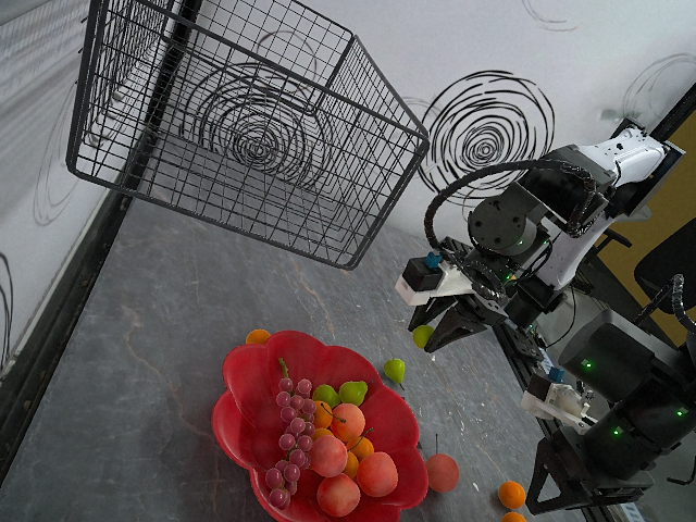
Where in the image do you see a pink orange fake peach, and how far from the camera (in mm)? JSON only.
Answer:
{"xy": [347, 423], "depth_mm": 570}

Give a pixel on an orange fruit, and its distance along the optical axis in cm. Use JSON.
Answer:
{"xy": [512, 491], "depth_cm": 63.1}

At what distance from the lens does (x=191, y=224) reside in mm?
780

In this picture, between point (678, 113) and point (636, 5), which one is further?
point (678, 113)

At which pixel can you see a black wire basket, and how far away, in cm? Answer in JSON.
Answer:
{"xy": [74, 149], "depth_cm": 22.0}

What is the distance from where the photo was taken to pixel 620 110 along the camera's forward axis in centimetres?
111.8

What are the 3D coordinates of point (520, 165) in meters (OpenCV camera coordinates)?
(0.146, -0.080, 0.422)

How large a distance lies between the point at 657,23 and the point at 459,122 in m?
0.433

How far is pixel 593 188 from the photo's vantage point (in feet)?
1.513

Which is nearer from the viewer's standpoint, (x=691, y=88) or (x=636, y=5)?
(x=636, y=5)

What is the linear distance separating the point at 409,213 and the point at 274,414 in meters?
0.747

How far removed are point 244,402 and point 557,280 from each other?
612mm

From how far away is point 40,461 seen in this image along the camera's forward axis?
16.47 inches

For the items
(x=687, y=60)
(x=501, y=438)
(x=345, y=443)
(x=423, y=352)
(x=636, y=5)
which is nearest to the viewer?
(x=345, y=443)

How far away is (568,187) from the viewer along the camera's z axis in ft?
1.788

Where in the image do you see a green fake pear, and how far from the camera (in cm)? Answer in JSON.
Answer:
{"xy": [393, 368], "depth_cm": 71.1}

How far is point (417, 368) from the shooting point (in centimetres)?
78.1

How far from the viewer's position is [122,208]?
29.58 inches

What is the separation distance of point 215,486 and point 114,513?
9.1 centimetres

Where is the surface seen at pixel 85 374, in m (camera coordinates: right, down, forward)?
(-0.262, 0.113, 0.498)

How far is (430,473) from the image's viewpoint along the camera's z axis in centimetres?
59.2
